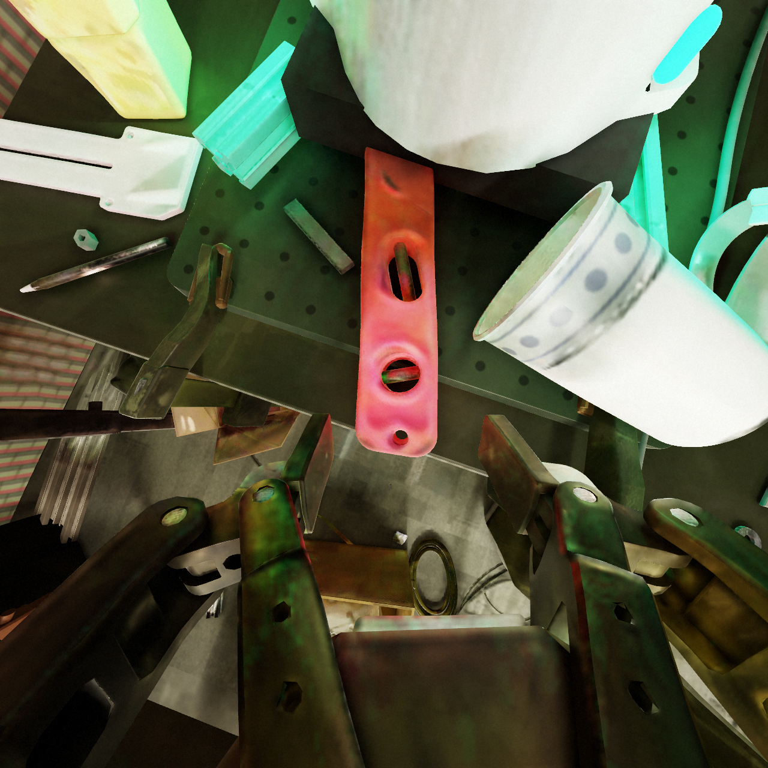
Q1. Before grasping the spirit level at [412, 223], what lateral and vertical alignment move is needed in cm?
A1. right 0.6, up 8.4

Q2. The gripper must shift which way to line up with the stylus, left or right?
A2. left

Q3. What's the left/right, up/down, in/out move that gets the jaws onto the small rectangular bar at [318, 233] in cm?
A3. left 4.7, up 8.0, forward 7.8

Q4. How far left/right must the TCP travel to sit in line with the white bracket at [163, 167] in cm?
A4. left 15.2

